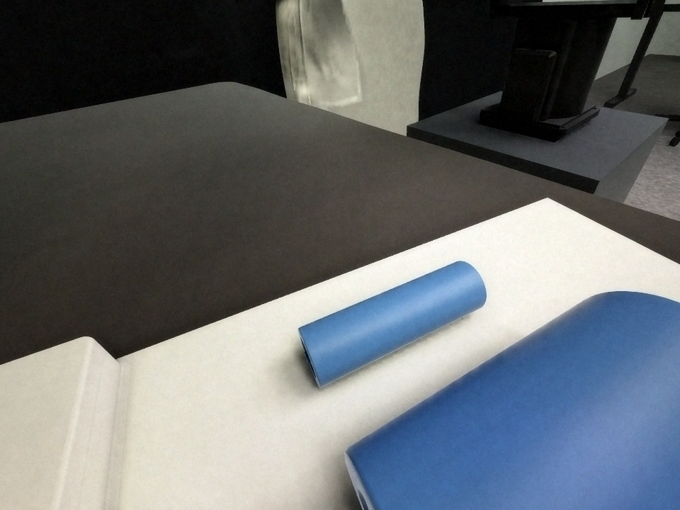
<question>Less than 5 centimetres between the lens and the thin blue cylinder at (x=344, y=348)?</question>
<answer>nope</answer>
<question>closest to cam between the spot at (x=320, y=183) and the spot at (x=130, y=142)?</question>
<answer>spot at (x=320, y=183)</answer>
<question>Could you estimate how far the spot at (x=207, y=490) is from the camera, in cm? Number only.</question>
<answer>6.5</answer>
